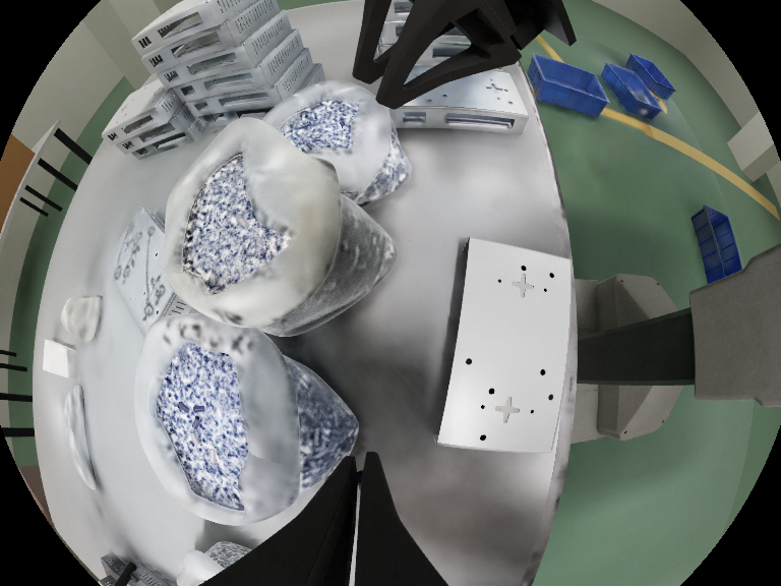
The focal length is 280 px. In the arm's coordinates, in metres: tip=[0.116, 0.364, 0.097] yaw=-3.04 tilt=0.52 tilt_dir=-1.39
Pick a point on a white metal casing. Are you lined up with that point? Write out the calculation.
White metal casing: pixel (534, 321)
Where the gripper would land: (384, 412)
Error right in the image: about 0.098 m
Error up in the image: about 0.057 m
Image right, in the arm's axes = (cos(yaw), sin(yaw)) = (cos(-3.04), sin(-3.04)) = (-0.995, -0.101)
Image up, in the arm's axes = (-sin(yaw), cos(yaw)) = (0.101, -0.995)
Move = error right * image right + error up * image up = 0.098 * (-0.995, -0.101) + 0.057 * (0.101, -0.995) = (-0.092, -0.067) m
Target = tip + move = (0.116, 0.364) + (-0.092, -0.067) = (0.024, 0.297) m
Length of the move = sqrt((-0.092)^2 + (-0.067)^2) = 0.114 m
Lined up (within 0.02 m)? 0.114 >= 0.02, so no
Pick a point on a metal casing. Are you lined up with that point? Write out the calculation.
Metal casing: pixel (155, 92)
Where the gripper would land: (384, 412)
Error right in the image: about -0.275 m
Error up in the image: about 0.316 m
Image right, in the arm's axes = (cos(yaw), sin(yaw)) = (cos(-3.04), sin(-3.04)) = (-0.995, -0.101)
Image up, in the arm's axes = (-sin(yaw), cos(yaw)) = (0.101, -0.995)
Move = error right * image right + error up * image up = -0.275 * (-0.995, -0.101) + 0.316 * (0.101, -0.995) = (0.306, -0.287) m
Target = tip + move = (0.116, 0.364) + (0.306, -0.287) = (0.422, 0.077) m
Length of the move = sqrt(0.306^2 + (-0.287)^2) = 0.420 m
Lined up (within 0.02 m)? 0.420 >= 0.02, so no
